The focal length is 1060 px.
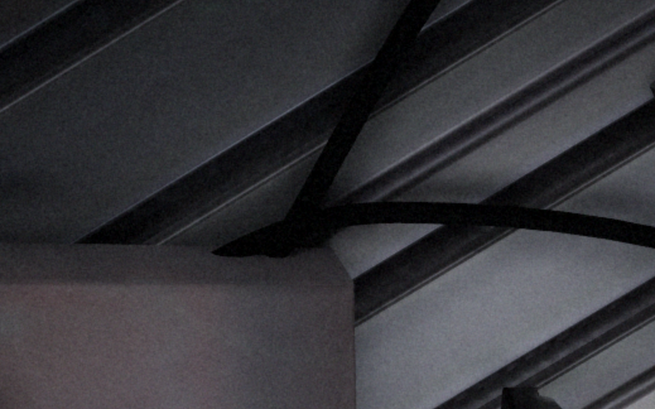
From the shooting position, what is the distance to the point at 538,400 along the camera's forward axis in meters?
0.186

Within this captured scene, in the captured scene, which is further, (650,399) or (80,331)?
(650,399)

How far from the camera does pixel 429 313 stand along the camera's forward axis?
0.779 ft

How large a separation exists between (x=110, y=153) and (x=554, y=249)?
0.101 metres

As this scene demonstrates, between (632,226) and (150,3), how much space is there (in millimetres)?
113

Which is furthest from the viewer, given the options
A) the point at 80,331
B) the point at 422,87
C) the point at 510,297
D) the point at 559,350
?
the point at 559,350

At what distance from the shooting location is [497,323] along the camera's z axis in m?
0.242

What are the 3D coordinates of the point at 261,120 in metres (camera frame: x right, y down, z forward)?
(-0.013, -0.017, 0.214)

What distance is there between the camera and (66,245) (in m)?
0.212

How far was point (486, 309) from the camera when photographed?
0.788 ft

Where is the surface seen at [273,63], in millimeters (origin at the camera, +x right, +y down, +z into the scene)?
(-11, -28, 211)

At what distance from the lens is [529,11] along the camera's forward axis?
0.221 m

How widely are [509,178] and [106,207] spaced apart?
86mm

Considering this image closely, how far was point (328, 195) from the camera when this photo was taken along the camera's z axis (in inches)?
8.76

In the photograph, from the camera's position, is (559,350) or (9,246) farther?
(559,350)

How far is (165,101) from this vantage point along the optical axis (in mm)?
208

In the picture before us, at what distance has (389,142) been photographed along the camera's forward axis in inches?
8.73

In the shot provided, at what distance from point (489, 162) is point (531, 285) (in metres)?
0.033

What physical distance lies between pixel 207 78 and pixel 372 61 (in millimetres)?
33

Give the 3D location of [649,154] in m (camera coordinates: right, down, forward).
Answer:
(0.071, -0.011, 0.236)

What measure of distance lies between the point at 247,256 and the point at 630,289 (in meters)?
0.092

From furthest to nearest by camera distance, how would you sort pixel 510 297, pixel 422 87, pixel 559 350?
pixel 559 350, pixel 510 297, pixel 422 87

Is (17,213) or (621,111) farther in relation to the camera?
(621,111)
